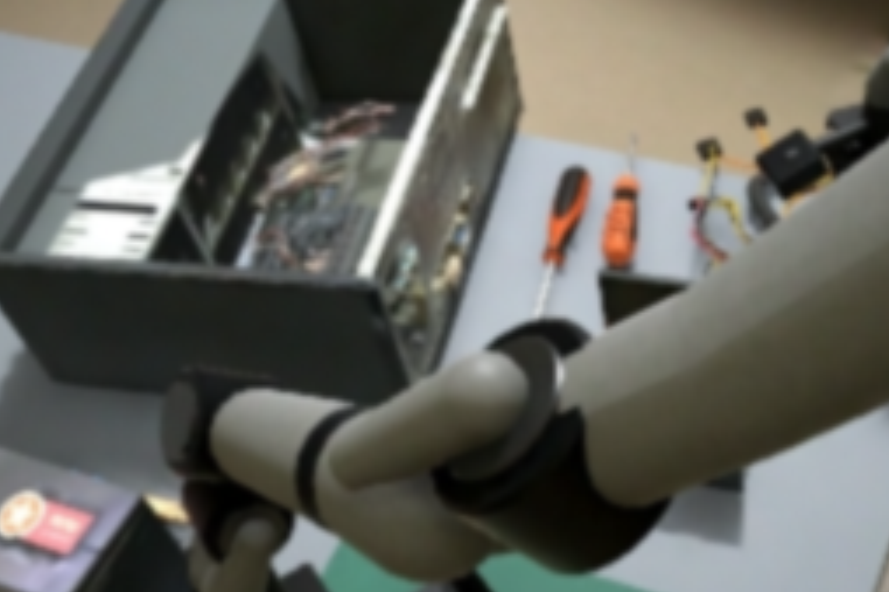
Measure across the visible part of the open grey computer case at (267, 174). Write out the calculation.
True size ≈ 43.2 cm
Edges: (25, 159), (496, 189)
Size in pixels = √((496 − 25)² + (189 − 159)²) = 472 px
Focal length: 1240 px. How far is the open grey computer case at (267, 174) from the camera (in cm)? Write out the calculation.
Distance from the camera = focal length × true size / size in pixels = 1240 × 43.2 / 472 = 113.5 cm
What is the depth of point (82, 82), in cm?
117.0
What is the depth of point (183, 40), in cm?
121.0
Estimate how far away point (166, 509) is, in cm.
106.6
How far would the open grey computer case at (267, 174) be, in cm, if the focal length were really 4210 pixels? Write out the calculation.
Distance from the camera = focal length × true size / size in pixels = 4210 × 43.2 / 472 = 385.3 cm
